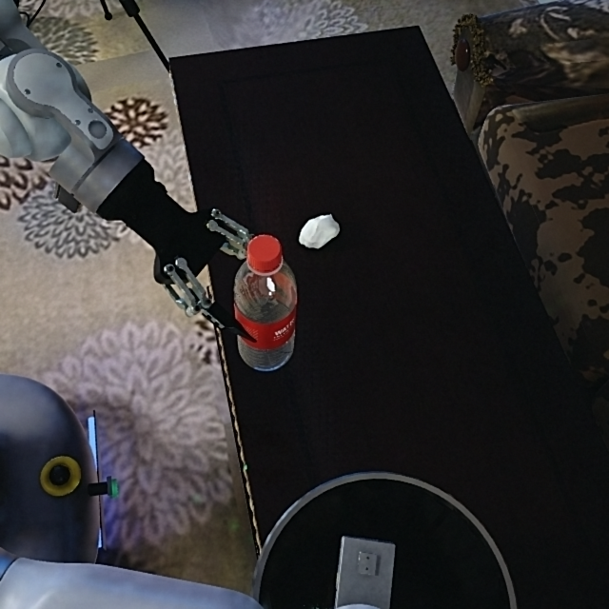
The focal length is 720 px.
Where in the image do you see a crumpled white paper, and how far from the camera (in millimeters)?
(316,235), 1032 millimeters

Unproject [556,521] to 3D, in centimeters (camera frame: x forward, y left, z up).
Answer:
(87.6, -30.7, -26.5)

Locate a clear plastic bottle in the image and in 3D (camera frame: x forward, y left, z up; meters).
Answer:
[254, 291], at (0.655, 0.046, 0.012)

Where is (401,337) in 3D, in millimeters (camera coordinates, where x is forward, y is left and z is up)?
(994, -134, -45)

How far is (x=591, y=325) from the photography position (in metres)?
1.48

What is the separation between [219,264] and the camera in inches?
41.09

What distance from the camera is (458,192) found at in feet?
3.69

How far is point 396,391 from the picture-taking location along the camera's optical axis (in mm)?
954

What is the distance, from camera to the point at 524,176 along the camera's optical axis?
1676 mm

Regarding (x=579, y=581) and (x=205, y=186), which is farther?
(x=205, y=186)

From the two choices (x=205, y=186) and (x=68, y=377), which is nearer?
(x=205, y=186)

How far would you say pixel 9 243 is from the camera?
2.02m

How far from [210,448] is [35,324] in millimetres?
586

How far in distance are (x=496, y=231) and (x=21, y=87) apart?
0.72 metres

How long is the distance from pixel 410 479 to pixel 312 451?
273 mm

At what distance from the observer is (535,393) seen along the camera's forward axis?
3.147 feet

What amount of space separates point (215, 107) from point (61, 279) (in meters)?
0.96

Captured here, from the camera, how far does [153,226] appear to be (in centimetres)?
68.0

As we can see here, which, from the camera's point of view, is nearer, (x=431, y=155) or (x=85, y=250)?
(x=431, y=155)
